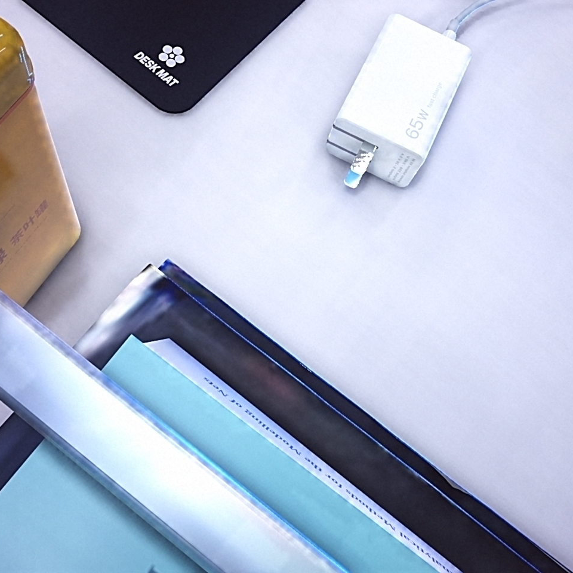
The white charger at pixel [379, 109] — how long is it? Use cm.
I'd say 7.2 centimetres.
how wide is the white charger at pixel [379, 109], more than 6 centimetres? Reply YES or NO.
NO.
